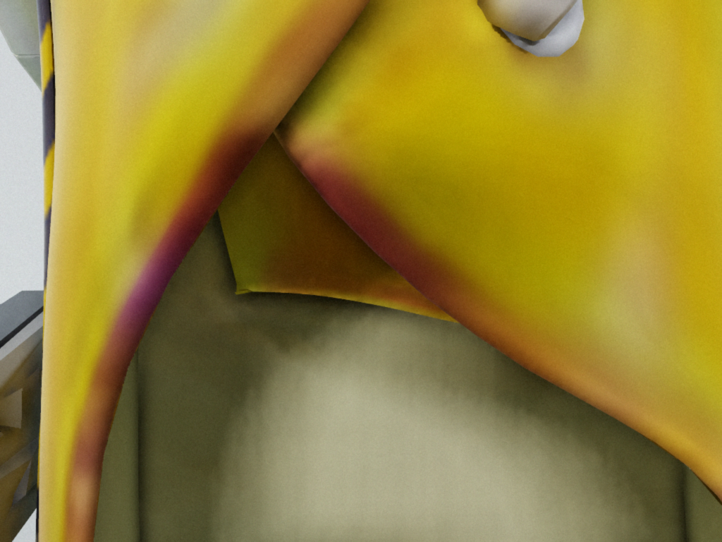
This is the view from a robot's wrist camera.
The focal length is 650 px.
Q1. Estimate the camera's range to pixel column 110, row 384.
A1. 3 cm

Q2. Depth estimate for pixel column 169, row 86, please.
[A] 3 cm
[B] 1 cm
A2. [A] 3 cm

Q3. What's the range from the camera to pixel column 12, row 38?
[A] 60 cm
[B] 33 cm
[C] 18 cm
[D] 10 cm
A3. [D] 10 cm

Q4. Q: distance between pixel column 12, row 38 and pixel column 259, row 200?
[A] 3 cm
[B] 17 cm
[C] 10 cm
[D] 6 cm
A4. [D] 6 cm

